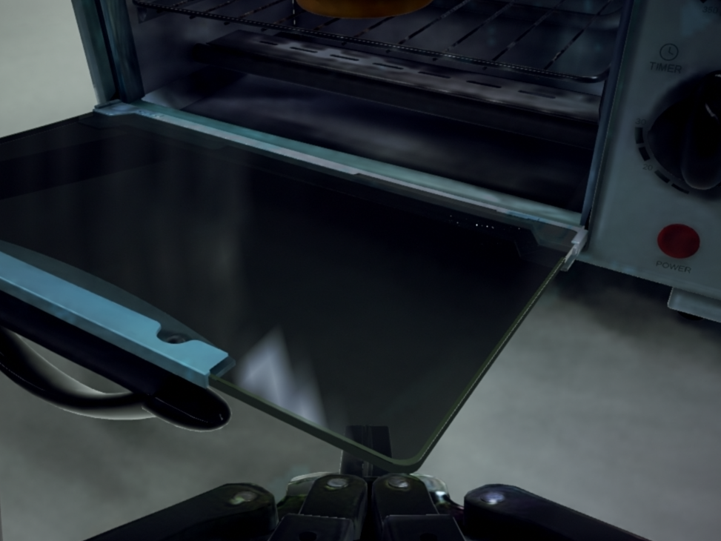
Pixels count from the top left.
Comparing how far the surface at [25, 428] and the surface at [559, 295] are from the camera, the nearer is the surface at [25, 428].
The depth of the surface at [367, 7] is 290 mm.
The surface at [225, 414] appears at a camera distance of 172 mm.
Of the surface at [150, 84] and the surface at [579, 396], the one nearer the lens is the surface at [579, 396].
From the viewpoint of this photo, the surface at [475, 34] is 394 mm away.
